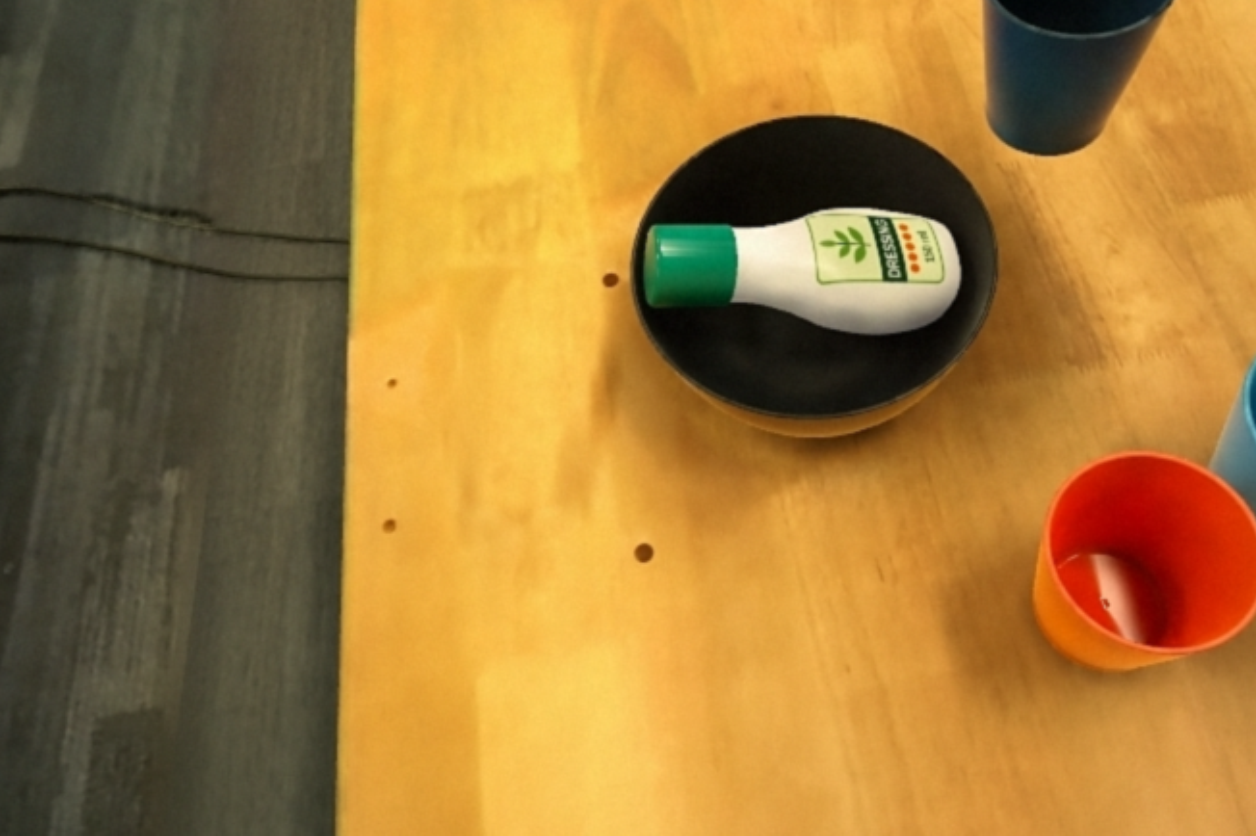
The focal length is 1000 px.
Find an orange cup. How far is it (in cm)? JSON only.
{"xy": [1158, 538], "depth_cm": 42.1}
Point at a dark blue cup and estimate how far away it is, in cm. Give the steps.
Pixel: (1054, 101)
Opposite edges: (982, 33), (1155, 33)
Apparent span = 1155 - 982 = 173 px
Actual span ≈ 6.8 cm
Depth = focal length × actual span / apparent span = 1000 × 6.8 / 173 = 39.3 cm
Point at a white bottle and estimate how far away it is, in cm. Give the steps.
Pixel: (890, 286)
Opposite edges: (738, 268), (961, 273)
Apparent span = √((961 - 738)² + (273 - 268)²) = 223 px
Actual span ≈ 10.7 cm
Depth = focal length × actual span / apparent span = 1000 × 10.7 / 223 = 48.0 cm
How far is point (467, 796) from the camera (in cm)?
44.0
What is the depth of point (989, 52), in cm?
43.7
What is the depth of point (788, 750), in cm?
43.0
